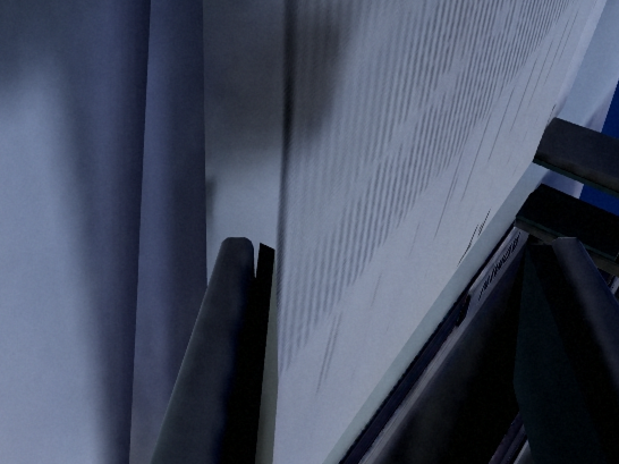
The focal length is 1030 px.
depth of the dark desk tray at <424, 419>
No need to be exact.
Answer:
Its depth is about 62 cm.
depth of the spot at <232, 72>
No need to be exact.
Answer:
Its depth is about 13 cm.
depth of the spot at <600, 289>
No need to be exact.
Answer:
Its depth is about 12 cm.
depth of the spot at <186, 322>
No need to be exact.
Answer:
Its depth is about 24 cm.
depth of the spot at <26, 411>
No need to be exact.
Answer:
Its depth is about 21 cm.
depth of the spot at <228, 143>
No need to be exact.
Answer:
Its depth is about 13 cm.
